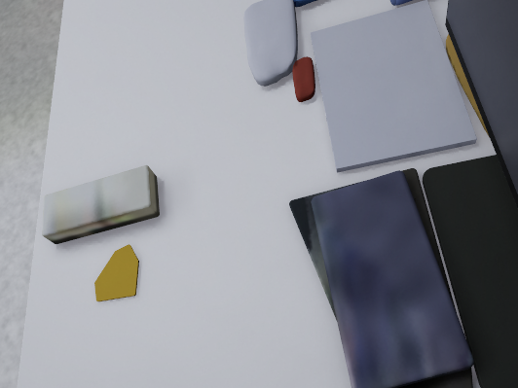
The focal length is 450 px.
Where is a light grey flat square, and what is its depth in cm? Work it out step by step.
Pixel: (383, 85)
Endpoints: (322, 98), (452, 71)
Apparent size = √((452 - 322)² + (98 - 71)²) = 133 px
Physical size ≈ 14.2 cm
Depth = focal length · physical size / apparent size = 450 · 14.2 / 133 = 48.0 cm
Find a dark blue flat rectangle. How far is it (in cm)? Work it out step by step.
Pixel: (375, 328)
Endpoints: (361, 182), (415, 383)
Apparent size = √((415 - 361)² + (383 - 182)²) = 208 px
Physical size ≈ 20.0 cm
Depth = focal length · physical size / apparent size = 450 · 20.0 / 208 = 43.3 cm
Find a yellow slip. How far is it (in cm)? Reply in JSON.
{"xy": [114, 277], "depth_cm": 52.4}
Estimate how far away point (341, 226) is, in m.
0.450
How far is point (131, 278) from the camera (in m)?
0.517
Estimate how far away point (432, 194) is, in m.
0.451
